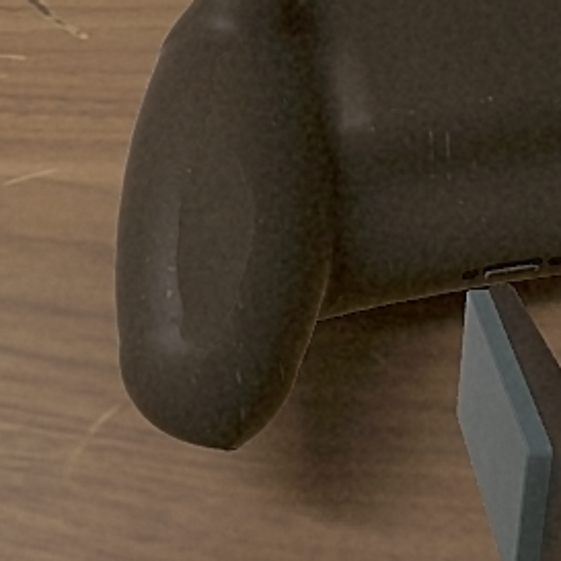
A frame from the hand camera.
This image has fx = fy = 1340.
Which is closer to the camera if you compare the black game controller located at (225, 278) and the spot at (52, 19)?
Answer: the black game controller located at (225, 278)
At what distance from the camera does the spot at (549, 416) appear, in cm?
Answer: 16 centimetres
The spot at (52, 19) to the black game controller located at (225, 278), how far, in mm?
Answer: 160 millimetres
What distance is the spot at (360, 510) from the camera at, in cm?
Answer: 27 centimetres
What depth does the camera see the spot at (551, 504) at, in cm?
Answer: 16 centimetres
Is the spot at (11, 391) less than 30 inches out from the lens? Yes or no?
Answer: yes
